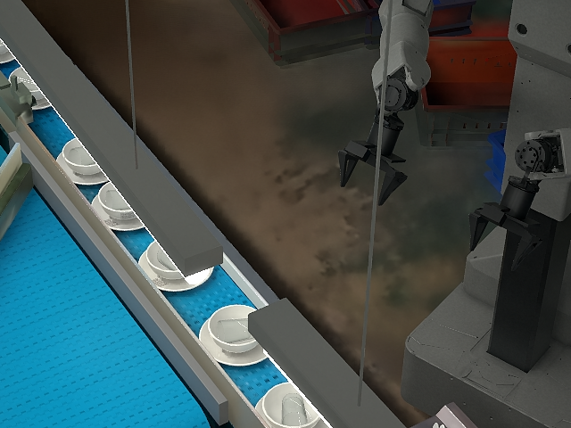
**Question:** camera to the point at [494, 207] longer than camera to the point at [458, 250]?
**Answer:** Nope

**Question:** Tell me the distance from the viewpoint to the point at [467, 174]. Report lengths in metres. Reply in plain English.
**Answer:** The distance between the lens and the point at [467, 174] is 4.66 m.

**Question:** For this image, determine the depth of the point at [83, 171]. Report lengths in metres. Reply in plain English.
**Answer:** Along the camera's viewing axis, the point at [83, 171] is 3.22 m out.

**Question:** Quick check: how far is the point at [14, 99] from the point at [494, 207], in metres? Reply in plain English.
**Answer:** A string stretched from the point at [14, 99] to the point at [494, 207] would measure 1.17 m.

**Question:** closer to camera: the point at [322, 127] or the point at [14, 99]? Reply in plain English.
**Answer:** The point at [322, 127] and the point at [14, 99] differ in depth, and the closer of them is the point at [14, 99].

**Question:** What is the distance between the camera and the point at [561, 56], in metres? Reply in plain English.
**Answer:** As far as I can tell, the point at [561, 56] is 2.98 m from the camera.

